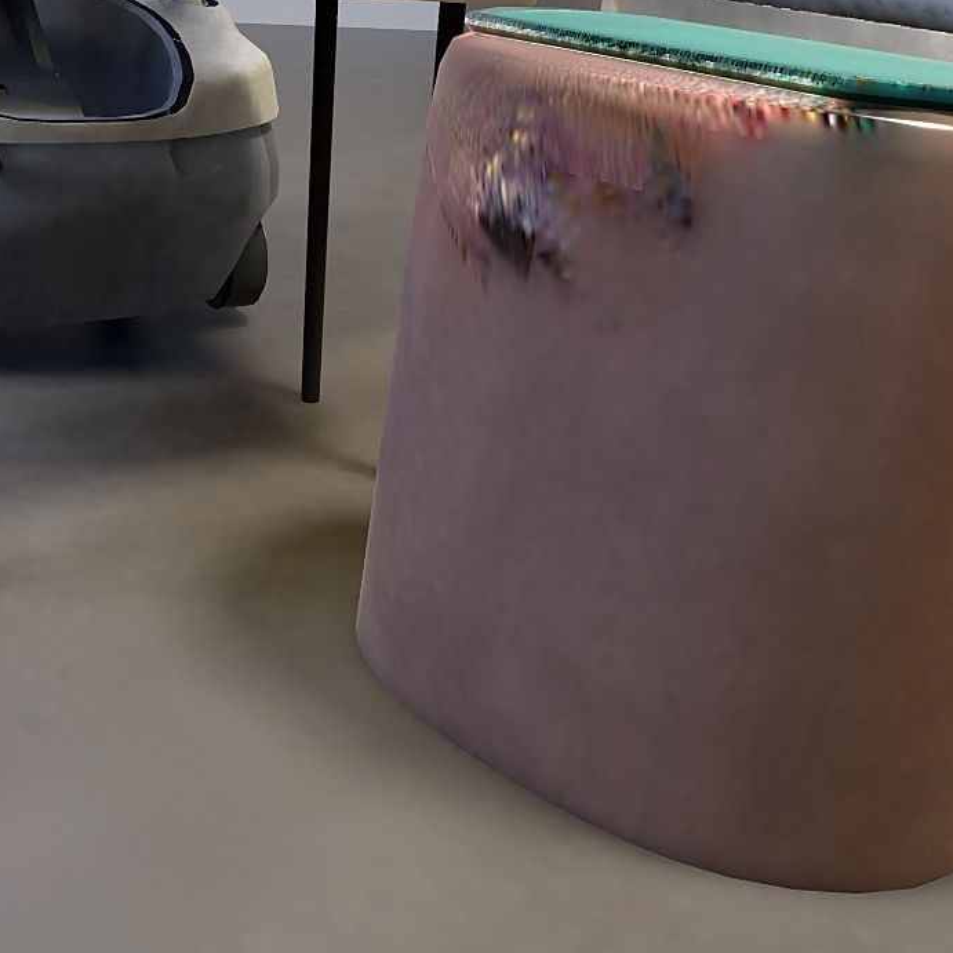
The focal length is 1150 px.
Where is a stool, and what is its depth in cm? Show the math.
Position in the image: (640, 613)
Endpoints: (683, 863), (793, 91)
Span in the image = √((793 - 683)² + (863 - 91)²) = 780 px
Real span ≈ 44.4 cm
Depth = focal length · real span / span in the image = 1150 · 44.4 / 780 = 65.5 cm
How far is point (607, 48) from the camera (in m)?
0.629
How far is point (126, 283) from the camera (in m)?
1.293
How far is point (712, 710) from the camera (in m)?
0.662
